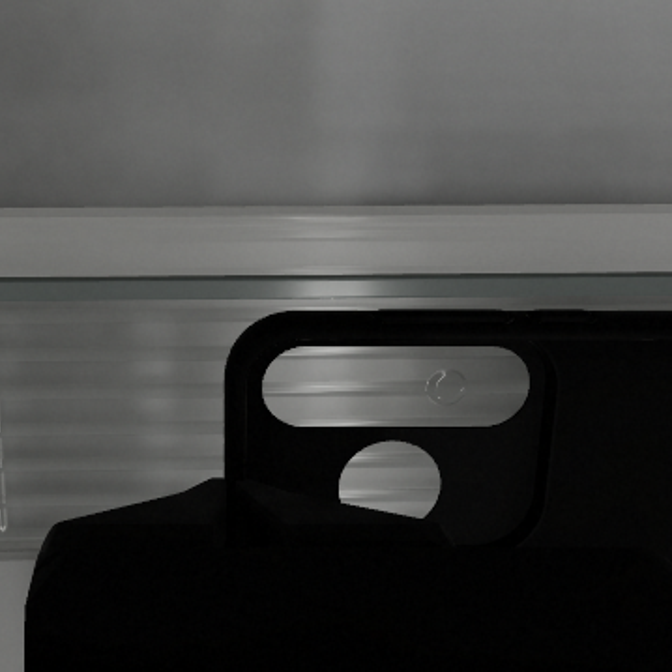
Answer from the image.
the spot at [131, 616] distance from viewpoint (inches):
3.4
direct distance the spot at [167, 32]–the spot at [289, 139] (inches):
1.5
depth to the spot at [562, 115] (inches):
8.4
the spot at [577, 109] depth from viewpoint (inches):
8.4
the spot at [450, 60] distance to camera (inches):
8.1
camera range to the spot at [289, 139] (inches):
8.0
the spot at [407, 45] camera distance (inches):
7.9
